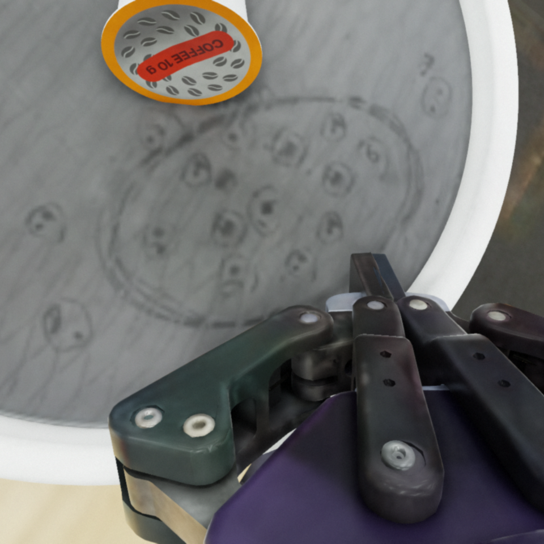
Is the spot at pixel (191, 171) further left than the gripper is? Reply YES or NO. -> YES
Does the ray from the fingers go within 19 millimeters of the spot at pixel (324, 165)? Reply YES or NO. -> NO
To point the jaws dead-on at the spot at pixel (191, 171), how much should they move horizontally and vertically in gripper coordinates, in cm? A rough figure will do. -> You'd move 6 centimeters to the left and 3 centimeters up.
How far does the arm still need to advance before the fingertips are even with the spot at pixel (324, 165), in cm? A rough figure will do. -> About 3 centimeters along the axis.
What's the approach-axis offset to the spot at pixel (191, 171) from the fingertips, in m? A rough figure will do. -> Close to 0.02 meters.
